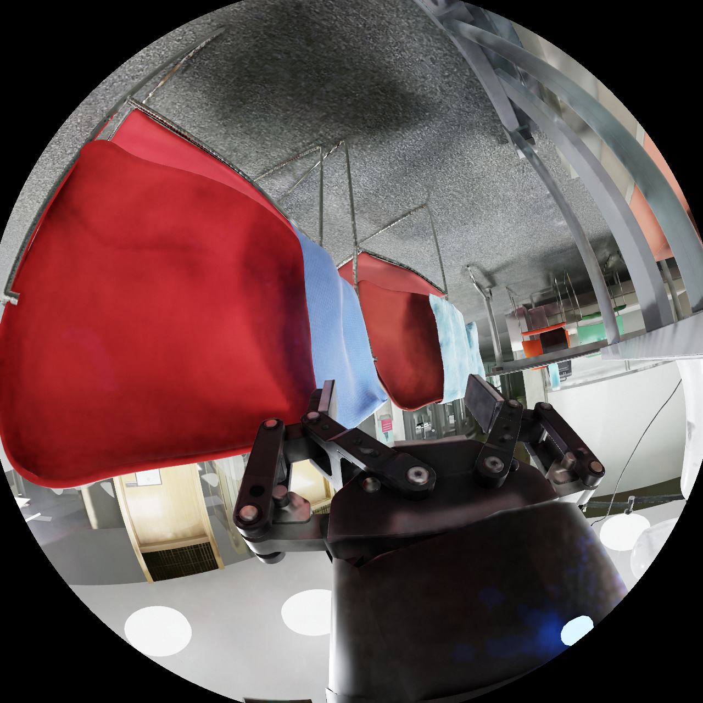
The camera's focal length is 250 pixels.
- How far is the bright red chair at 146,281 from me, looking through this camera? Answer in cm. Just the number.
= 15.0
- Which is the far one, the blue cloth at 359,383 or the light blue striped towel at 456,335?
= light blue striped towel
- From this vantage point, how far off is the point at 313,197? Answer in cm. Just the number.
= 82.4
